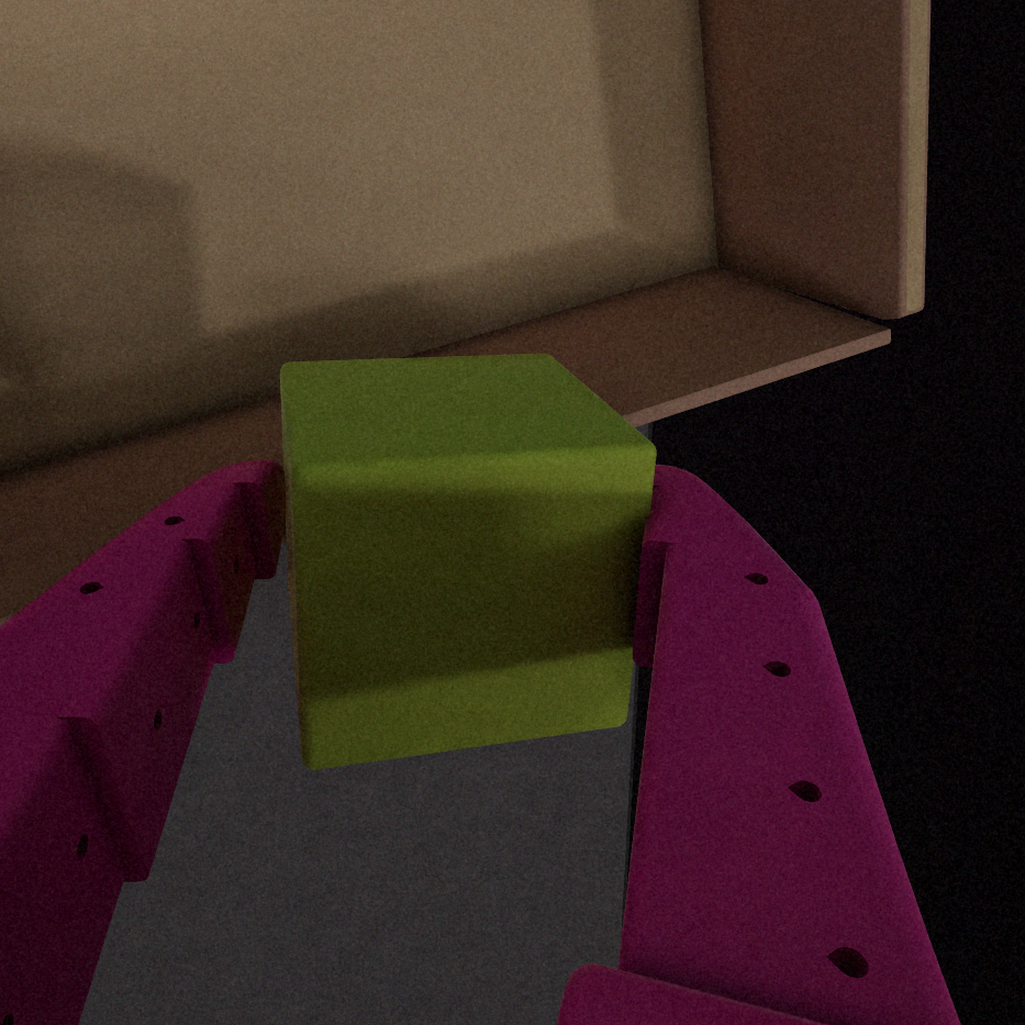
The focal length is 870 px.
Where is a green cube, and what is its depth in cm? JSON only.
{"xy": [497, 572], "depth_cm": 7.4}
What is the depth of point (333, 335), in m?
0.16
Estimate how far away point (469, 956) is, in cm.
22.3
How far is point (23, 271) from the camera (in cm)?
13.6
